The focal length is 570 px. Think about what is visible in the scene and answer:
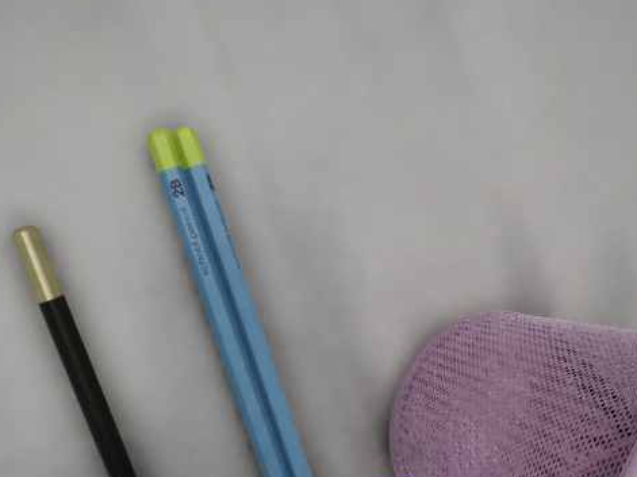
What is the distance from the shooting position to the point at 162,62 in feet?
0.560

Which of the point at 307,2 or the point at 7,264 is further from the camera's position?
the point at 307,2

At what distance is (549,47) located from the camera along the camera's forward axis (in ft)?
0.705

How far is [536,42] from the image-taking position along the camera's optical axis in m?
0.213

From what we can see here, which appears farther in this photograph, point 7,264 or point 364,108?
point 364,108

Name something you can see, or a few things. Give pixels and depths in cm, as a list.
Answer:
- black pencil [106,430]: 15.7 cm
- pink mesh pen holder [452,427]: 15.7 cm
- light blue pencil [294,450]: 17.4 cm

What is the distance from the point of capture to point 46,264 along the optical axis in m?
0.154

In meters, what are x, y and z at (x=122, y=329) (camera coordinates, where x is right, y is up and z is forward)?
(-0.058, -0.027, 0.165)

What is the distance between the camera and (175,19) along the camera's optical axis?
0.565 ft

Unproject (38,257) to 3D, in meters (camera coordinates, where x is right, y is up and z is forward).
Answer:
(-0.077, -0.005, 0.152)

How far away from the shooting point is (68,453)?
16.0cm

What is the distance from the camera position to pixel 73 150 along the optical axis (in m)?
0.162

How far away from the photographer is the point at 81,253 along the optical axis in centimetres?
16.2

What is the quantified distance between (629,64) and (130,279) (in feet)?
0.655

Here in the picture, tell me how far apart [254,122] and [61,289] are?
0.076 meters

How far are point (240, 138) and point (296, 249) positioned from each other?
1.54 inches

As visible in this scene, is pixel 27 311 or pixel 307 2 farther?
pixel 307 2

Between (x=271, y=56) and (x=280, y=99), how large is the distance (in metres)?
0.014
